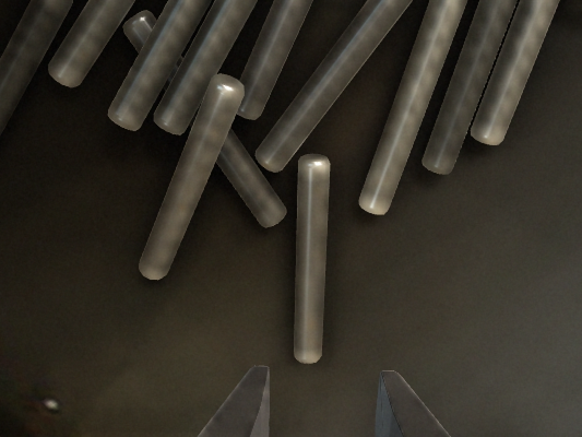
Q: How far from the camera would you say the metal pin at column 316, row 220 is?
A. 14 centimetres
B. 28 centimetres
C. 54 centimetres
A: A. 14 centimetres
Q: I'd like the distance from the camera to point column 59, row 192.
A. 15 centimetres
B. 21 centimetres
A: A. 15 centimetres
Q: What's the length of the vector from the metal pin at column 316, row 220 to point column 126, row 237?
A. 5 centimetres
B. 8 centimetres
A: A. 5 centimetres
Q: How much distance separates the camera from point column 73, row 118?
A. 27 centimetres
B. 14 centimetres
A: B. 14 centimetres
